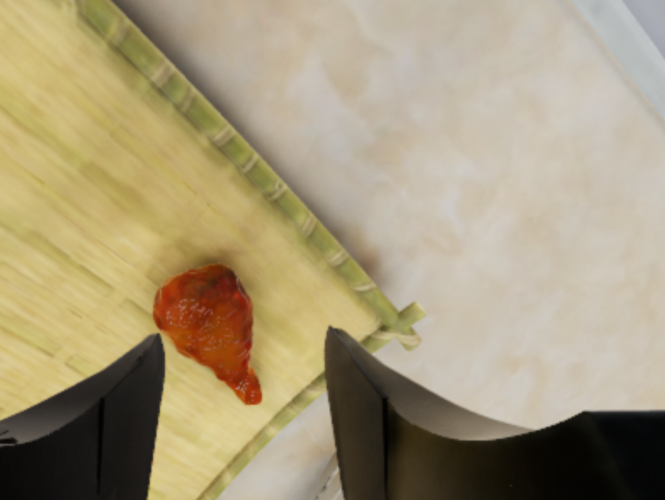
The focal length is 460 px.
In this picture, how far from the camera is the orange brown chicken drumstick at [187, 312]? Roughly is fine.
~0.17 meters
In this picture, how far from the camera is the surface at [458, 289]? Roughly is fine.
~0.26 meters
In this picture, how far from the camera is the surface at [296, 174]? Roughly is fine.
~0.21 meters
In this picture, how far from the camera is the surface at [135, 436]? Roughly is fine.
~0.11 meters
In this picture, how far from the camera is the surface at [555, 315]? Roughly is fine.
~0.30 meters
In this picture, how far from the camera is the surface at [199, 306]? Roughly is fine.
~0.17 meters
